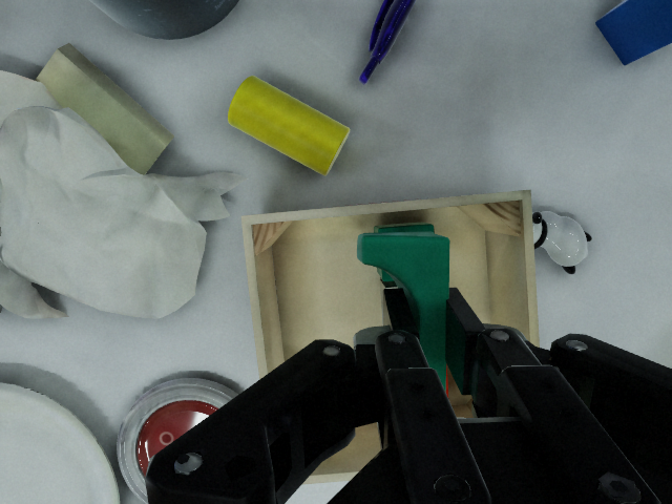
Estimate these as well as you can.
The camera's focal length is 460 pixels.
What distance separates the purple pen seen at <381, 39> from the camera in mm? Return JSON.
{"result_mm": 247}

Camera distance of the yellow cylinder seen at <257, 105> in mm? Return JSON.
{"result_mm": 235}

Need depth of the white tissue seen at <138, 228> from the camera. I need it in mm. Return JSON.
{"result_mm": 241}

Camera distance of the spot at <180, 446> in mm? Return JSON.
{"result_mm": 86}

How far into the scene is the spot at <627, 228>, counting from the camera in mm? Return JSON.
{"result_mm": 269}

